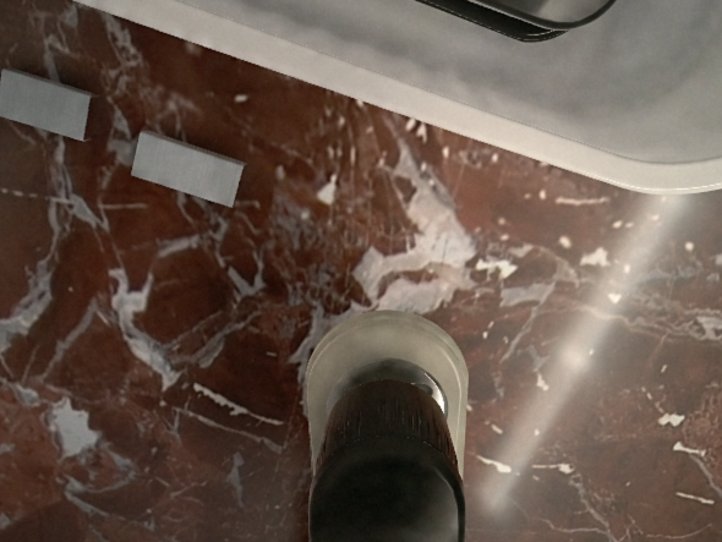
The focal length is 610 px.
> How far does the camera sit from point column 74, row 126?
17.7cm
> Let me check the distance from point column 60, row 378 to point column 31, row 510.
5.4cm
> Determine whether point column 31, row 510 is positioned at a distance of less than 10cm from the camera.
no
